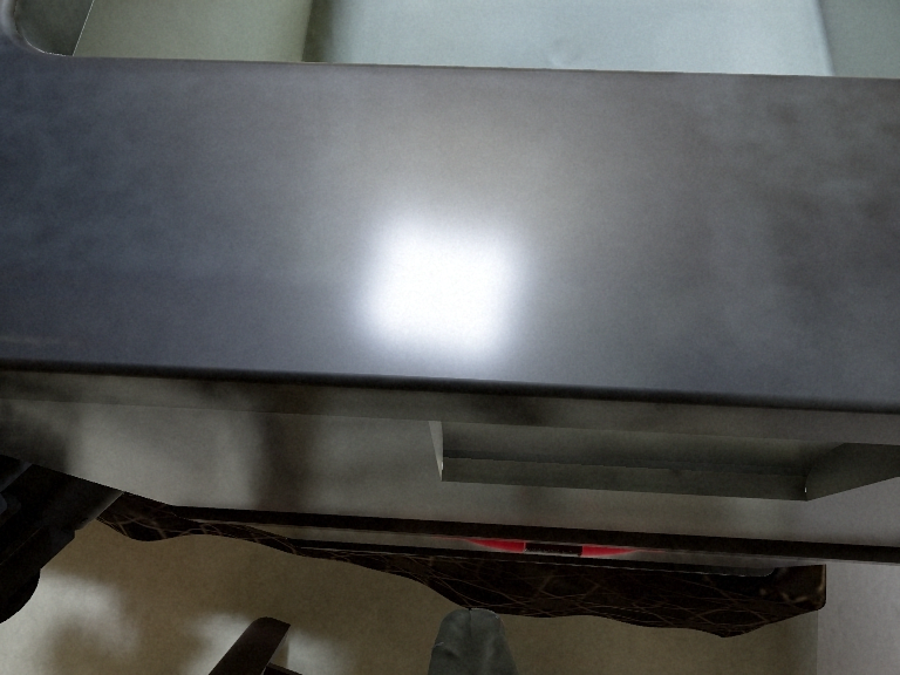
the spot at pixel [656, 179] horizontal offset from tool tip: right by 1 inch
the spot at pixel [334, 59] offset above or below gripper aim (wrist camera): up by 2 inches
fingertip distance (the spot at pixel [693, 54]): 12 inches
fingertips to the spot at pixel [334, 59] along approach axis: 11 inches
